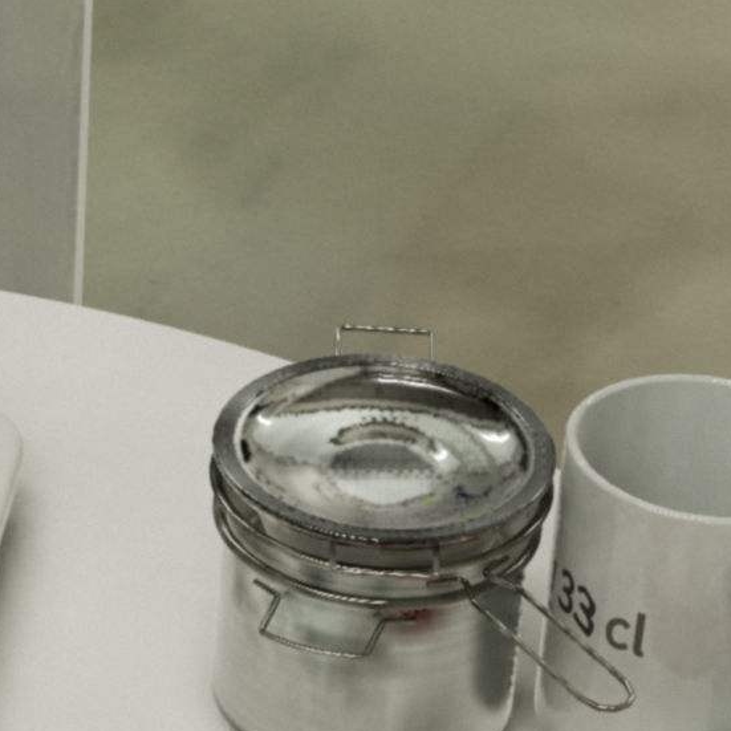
<question>I want to know how far the canister located at 407,687 is from the camera.</question>
<answer>Roughly 1.03 m.</answer>
<question>nearer the camera? the white mug located at 664,559 or the spot at 190,235</question>
<answer>The white mug located at 664,559.</answer>
<question>How far is it from the white mug located at 664,559 over to the steel saucepan located at 244,526?</question>
<answer>Roughly 0.12 m.</answer>
<question>What is the distance between the camera and the steel saucepan located at 244,526?</question>
<answer>Roughly 1.02 m.</answer>
<question>Between the spot at 258,597 and the spot at 251,308, what's closest to the camera?</question>
<answer>The spot at 258,597.</answer>
<question>depth check: the spot at 547,528 beyond the spot at 625,336? (yes/no)</question>
<answer>No.</answer>
<question>Give the depth of the spot at 634,297 relative to the camera.</question>
<answer>Roughly 2.80 m.</answer>
<question>I'd like the distance from the camera to the spot at 656,197.</question>
<answer>Roughly 2.95 m.</answer>
